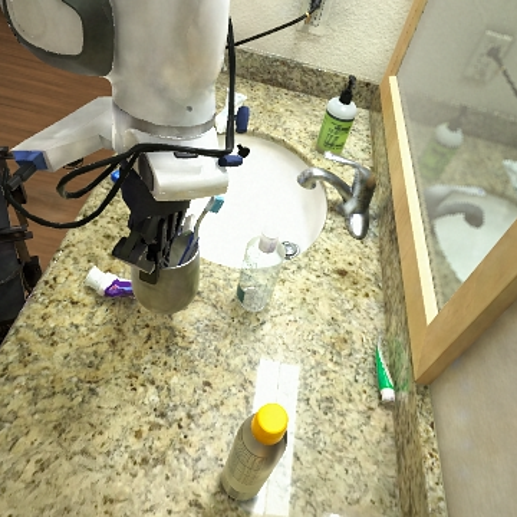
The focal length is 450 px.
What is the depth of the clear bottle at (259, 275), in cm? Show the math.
Actual size ≈ 5.4 cm
Edge pixels: (241, 270), (276, 280)
Size in the image = √((276 − 241)² + (280 − 270)²) = 36 px
Depth = focal length × actual size / size in the image = 450 × 5.4 / 36 = 67.5 cm
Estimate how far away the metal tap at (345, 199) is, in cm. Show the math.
Actual size ≈ 15.9 cm
Edge pixels: (312, 166), (368, 221)
Size in the image = √((368 − 312)² + (221 − 166)²) = 78 px
Depth = focal length × actual size / size in the image = 450 × 15.9 / 78 = 91.7 cm
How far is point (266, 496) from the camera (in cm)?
54.7
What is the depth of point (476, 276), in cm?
50.8
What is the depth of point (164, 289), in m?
0.554
